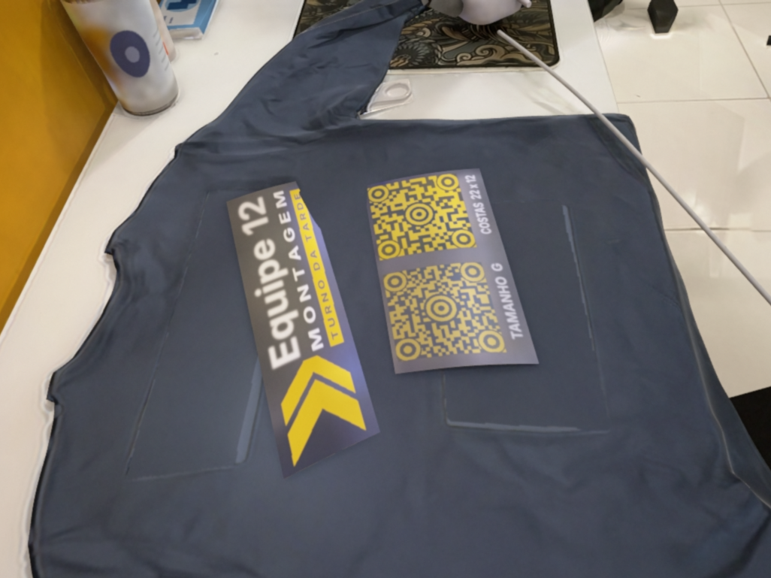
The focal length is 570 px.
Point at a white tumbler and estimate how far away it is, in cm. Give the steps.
Position in the image: (119, 29)
Edge pixels: (97, 63), (159, 29)
Apparent size = √((159 - 97)² + (63 - 29)²) = 71 px
Physical size ≈ 8.4 cm
Depth = focal length × physical size / apparent size = 570 × 8.4 / 71 = 67.4 cm
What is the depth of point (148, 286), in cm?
56.0
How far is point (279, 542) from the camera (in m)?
0.413
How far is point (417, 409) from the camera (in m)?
0.461
